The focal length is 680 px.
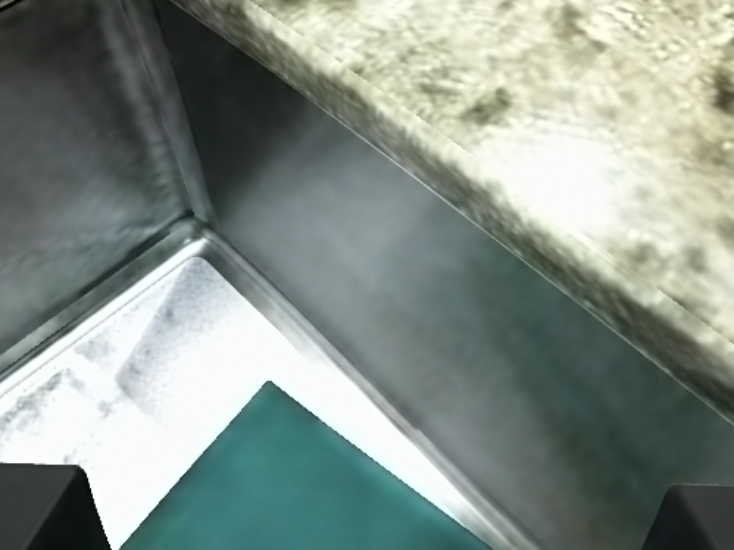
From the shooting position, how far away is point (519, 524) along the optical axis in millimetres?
228

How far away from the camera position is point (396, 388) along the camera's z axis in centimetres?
24.0

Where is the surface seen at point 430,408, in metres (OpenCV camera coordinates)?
(0.021, 0.043, 0.227)

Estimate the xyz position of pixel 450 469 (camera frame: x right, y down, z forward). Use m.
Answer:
(0.029, 0.067, 0.244)

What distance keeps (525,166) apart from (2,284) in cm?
19.0

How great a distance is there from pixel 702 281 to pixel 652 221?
0.013 meters

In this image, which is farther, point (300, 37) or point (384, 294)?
point (384, 294)

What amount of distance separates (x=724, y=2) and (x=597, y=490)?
120mm

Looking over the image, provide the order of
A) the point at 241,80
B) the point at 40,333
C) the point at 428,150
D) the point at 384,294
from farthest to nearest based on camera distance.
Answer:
the point at 40,333 > the point at 384,294 > the point at 241,80 > the point at 428,150

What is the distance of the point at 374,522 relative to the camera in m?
0.213

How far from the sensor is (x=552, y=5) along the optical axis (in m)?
0.142

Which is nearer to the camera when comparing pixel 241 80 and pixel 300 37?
pixel 300 37

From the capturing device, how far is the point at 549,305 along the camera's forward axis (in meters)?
0.143

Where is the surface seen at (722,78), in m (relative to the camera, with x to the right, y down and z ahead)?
(0.071, -0.039, 0.133)

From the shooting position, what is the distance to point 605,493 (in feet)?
0.580

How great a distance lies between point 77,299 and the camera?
0.266 meters

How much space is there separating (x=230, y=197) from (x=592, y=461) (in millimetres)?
149

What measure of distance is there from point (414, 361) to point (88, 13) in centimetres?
14.0

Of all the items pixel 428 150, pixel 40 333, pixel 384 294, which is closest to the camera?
pixel 428 150

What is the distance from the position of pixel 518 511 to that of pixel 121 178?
174 mm

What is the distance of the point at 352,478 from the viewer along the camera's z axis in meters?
0.219

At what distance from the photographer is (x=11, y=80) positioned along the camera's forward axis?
18.5cm
